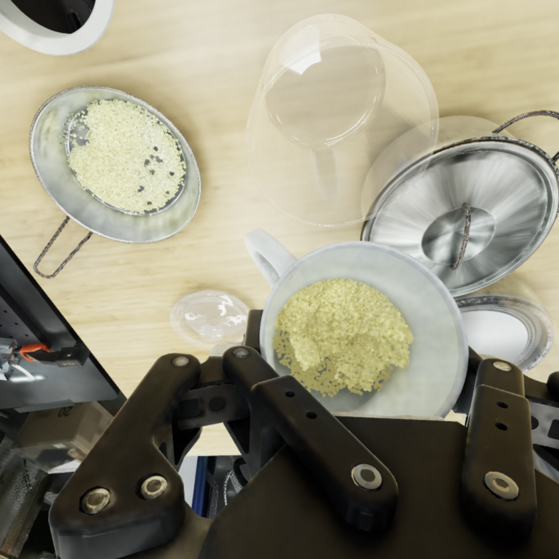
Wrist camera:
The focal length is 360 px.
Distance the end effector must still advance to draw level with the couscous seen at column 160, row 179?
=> ~5 inches
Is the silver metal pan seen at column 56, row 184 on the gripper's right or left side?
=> Left
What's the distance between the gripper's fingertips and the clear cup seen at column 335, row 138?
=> ~6 inches
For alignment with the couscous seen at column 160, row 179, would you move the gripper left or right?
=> Left
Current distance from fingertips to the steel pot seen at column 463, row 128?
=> ~6 inches
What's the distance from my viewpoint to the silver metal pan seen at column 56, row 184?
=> ~11 inches
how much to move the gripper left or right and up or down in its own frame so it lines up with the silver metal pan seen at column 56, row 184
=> Left 8 inches, up 2 inches
